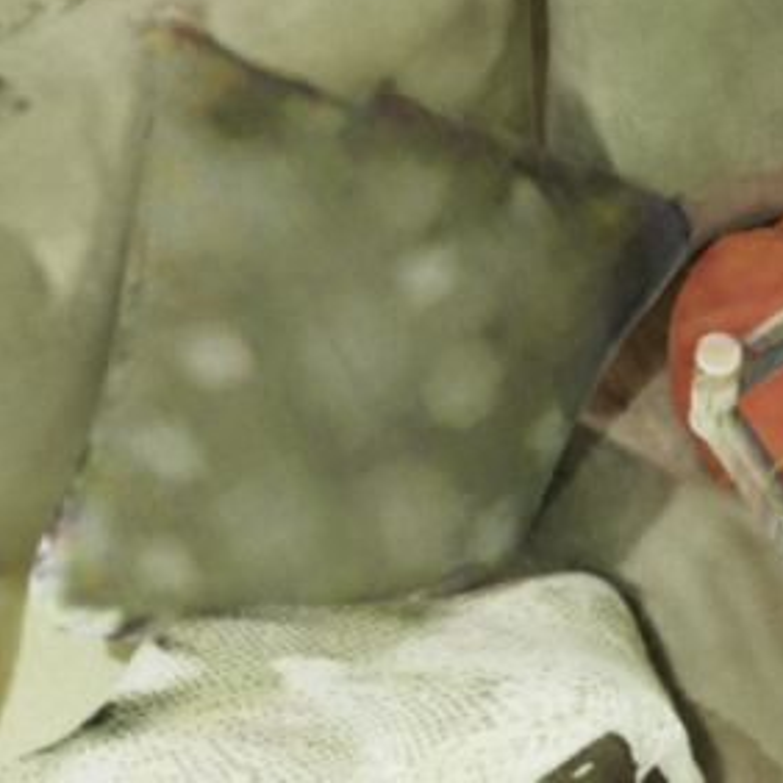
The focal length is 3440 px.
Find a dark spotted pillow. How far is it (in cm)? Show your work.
Location: (329, 281)
Endpoints: (246, 604), (430, 100)
Span in pixels = sqrt((430 - 246)**2 + (604 - 100)**2) = 537 px
Actual span ~ 42.7 cm
Distance = focal length * actual span / span in pixels = 3440 * 42.7 / 537 = 273.5 cm
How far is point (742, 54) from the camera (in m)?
2.896
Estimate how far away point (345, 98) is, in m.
2.723
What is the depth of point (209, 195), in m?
2.668
